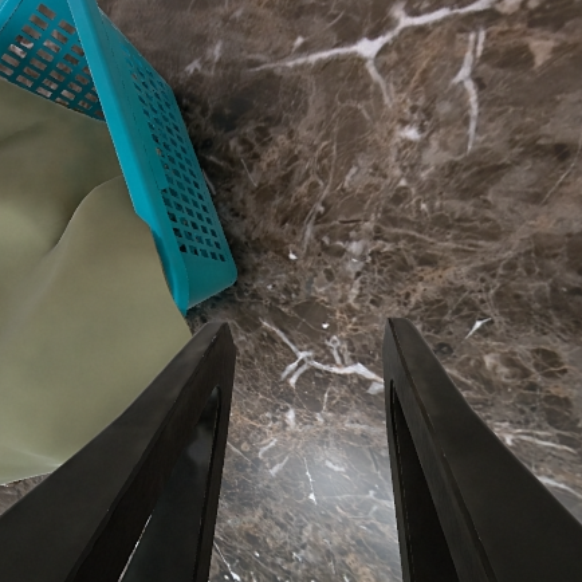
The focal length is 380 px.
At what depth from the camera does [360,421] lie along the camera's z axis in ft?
0.862

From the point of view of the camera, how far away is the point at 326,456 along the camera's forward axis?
0.913 ft

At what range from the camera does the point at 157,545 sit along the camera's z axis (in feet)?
0.269

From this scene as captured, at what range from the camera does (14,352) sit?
19.6cm

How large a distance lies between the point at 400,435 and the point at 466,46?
0.235m

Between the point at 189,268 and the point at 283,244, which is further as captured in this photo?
the point at 283,244

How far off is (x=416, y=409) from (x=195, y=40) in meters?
0.366

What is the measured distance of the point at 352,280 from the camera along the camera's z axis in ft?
0.857

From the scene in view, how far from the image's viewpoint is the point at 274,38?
11.29 inches

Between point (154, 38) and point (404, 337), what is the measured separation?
38.9cm

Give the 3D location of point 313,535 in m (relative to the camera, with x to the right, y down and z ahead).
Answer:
(0.019, 0.181, 0.287)

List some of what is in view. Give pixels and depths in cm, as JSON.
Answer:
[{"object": "teal plastic basket", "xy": [212, 274], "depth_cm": 26.6}]

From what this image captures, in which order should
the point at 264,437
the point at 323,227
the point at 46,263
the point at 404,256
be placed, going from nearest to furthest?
the point at 46,263 → the point at 404,256 → the point at 323,227 → the point at 264,437

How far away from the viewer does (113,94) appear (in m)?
0.219

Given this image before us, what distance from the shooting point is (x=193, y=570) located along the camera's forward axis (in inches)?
3.14

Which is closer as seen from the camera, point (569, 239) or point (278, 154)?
point (569, 239)

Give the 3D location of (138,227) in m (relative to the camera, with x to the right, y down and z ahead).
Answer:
(-0.077, -0.033, 0.207)

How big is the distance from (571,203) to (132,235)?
23.2 centimetres
